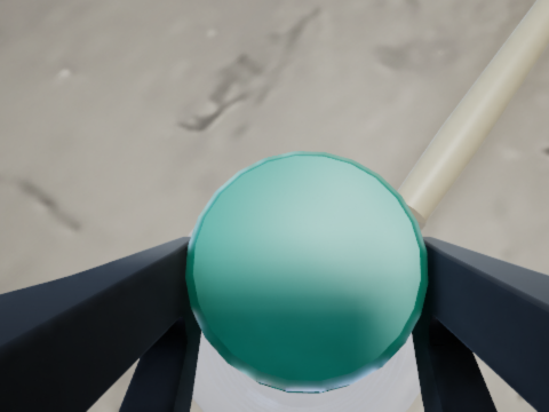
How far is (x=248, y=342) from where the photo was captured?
7.4cm

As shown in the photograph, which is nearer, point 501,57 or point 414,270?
point 414,270

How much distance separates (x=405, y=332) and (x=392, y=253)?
1.1 cm

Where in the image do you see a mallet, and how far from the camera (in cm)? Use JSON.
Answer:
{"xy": [509, 58], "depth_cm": 31.5}

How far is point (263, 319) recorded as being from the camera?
7.5 centimetres

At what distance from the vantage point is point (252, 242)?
7.8 cm

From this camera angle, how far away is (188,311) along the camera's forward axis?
0.08 m

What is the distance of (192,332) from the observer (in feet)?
0.28

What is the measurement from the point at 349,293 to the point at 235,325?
1.6cm

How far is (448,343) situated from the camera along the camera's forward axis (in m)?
0.08

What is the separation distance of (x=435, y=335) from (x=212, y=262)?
0.03m

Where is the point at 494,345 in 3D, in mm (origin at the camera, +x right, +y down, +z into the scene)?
(22, 14, 54)

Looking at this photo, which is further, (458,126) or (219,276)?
(458,126)

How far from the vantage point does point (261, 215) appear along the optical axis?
0.08 metres

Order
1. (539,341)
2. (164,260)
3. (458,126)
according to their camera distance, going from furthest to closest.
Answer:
(458,126)
(164,260)
(539,341)

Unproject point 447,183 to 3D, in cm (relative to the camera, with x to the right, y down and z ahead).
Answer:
(9.9, -1.3, 30.8)

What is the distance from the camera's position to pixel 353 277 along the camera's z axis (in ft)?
0.25

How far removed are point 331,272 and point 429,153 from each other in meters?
0.25
